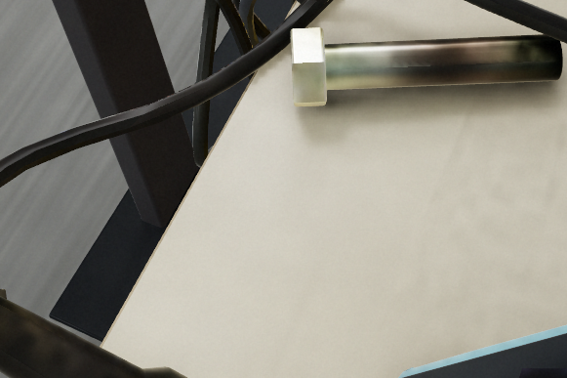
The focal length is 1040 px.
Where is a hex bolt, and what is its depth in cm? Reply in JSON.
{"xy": [371, 67], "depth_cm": 22.0}
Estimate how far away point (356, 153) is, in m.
0.222
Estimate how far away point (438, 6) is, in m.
0.242
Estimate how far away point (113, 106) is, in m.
0.996
